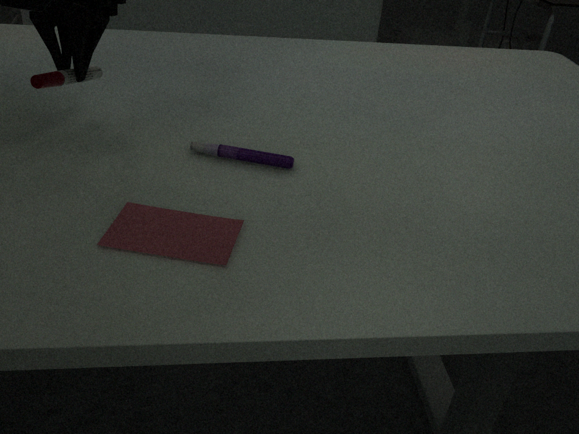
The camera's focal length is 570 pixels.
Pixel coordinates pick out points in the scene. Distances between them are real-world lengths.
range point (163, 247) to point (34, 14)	28.7 cm
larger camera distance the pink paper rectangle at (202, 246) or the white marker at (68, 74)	the white marker
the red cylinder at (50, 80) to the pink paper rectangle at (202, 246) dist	24.0 cm
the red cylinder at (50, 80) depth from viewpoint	58.4 cm
